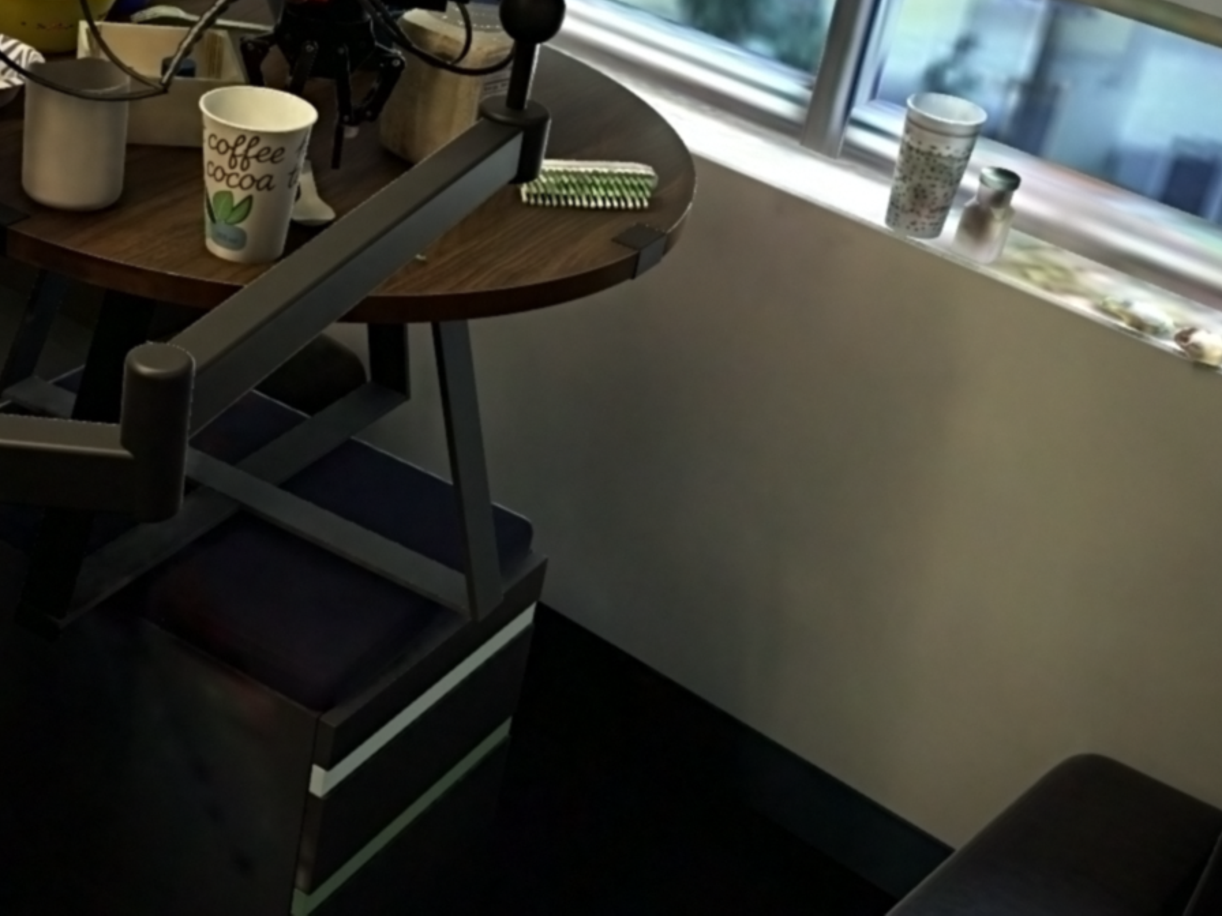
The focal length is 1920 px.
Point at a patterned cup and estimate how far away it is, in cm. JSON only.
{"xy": [243, 231], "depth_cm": 144.8}
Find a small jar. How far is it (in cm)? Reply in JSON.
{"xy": [979, 216], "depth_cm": 216.6}
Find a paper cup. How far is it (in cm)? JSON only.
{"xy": [932, 171], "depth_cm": 217.5}
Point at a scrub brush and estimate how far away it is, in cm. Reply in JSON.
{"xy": [610, 177], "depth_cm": 164.6}
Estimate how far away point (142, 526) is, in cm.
187.8
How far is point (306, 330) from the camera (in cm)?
74.3
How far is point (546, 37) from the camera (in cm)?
90.1
